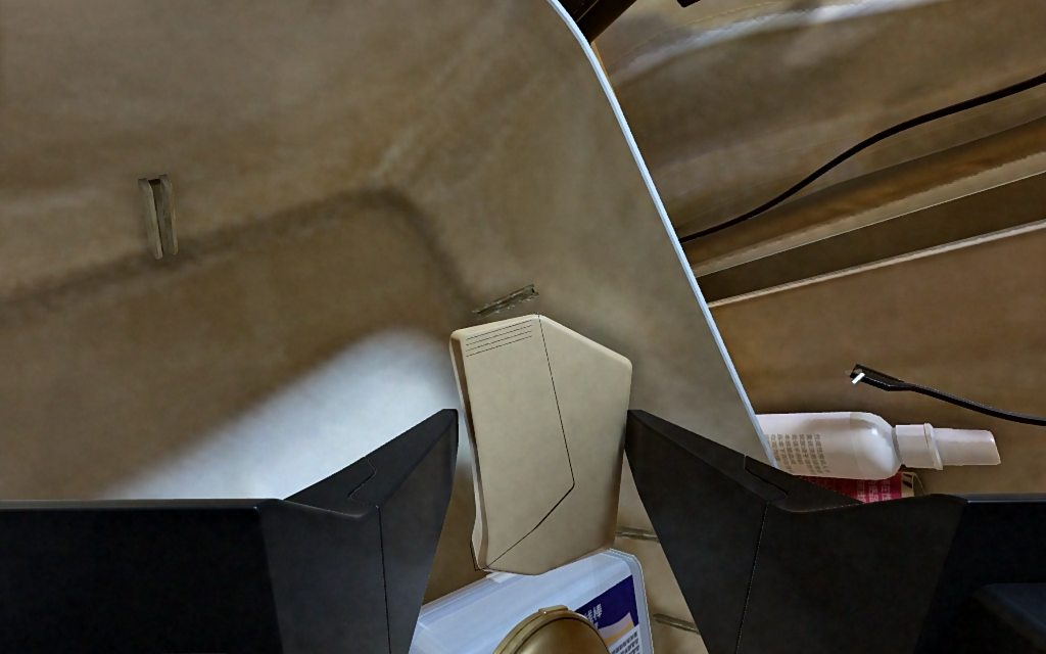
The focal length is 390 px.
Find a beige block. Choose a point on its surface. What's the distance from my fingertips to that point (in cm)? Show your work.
Where the fingertips would meet: at (533, 429), depth ≈ 10.8 cm
Beige block: at (533, 401), depth ≈ 9.9 cm
Ahead = object depth - fingertip depth = 9.9 - 10.8 = -0.9 cm
Right of the fingertips ≈ 0.0 cm
Down from the fingertips ≈ -0.9 cm
Total distance = sqrt(ahead^2 + right^2 + down^2) = sqrt((-0.9)^2 + 0.0^2 + (-0.9)^2) = 1.3 cm
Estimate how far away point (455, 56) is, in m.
0.10
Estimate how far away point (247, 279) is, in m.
0.12
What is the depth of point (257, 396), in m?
0.11
